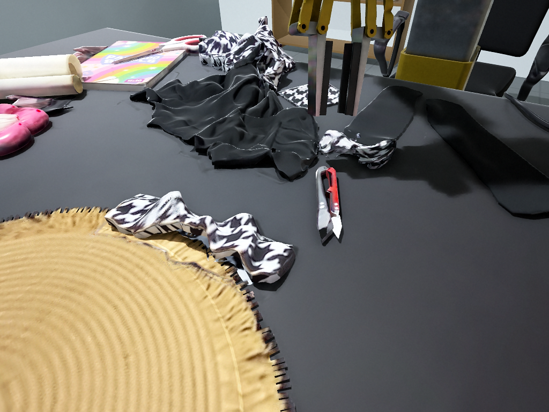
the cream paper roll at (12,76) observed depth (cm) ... 49.1
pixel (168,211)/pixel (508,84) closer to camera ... pixel (168,211)
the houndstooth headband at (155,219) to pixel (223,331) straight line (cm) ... 11.7
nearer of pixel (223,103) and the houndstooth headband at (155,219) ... houndstooth headband at (155,219)
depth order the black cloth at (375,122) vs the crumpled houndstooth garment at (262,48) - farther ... crumpled houndstooth garment
